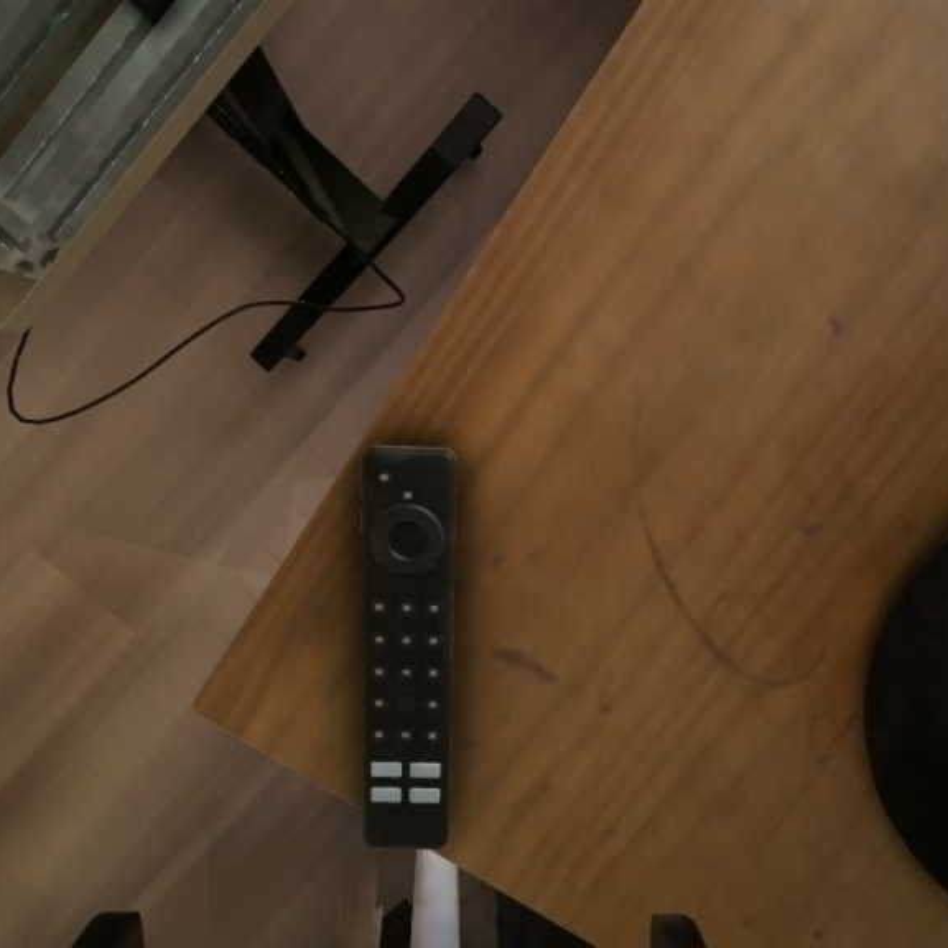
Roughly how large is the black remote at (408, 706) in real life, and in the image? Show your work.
Real span ≈ 14.8 cm
Endpoints: (408, 446), (408, 848)
Apparent span = 848 - 446 = 402 px
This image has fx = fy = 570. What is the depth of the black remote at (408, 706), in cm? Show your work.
Depth = focal length * real span / apparent span = 570 * 14.8 / 402 = 21.0 cm
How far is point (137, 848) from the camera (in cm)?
124.6
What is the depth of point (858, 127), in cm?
19.6
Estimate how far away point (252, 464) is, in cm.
115.4
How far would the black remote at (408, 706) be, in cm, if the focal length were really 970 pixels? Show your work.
Depth = focal length * real span / apparent span = 970 * 14.8 / 402 = 35.7 cm
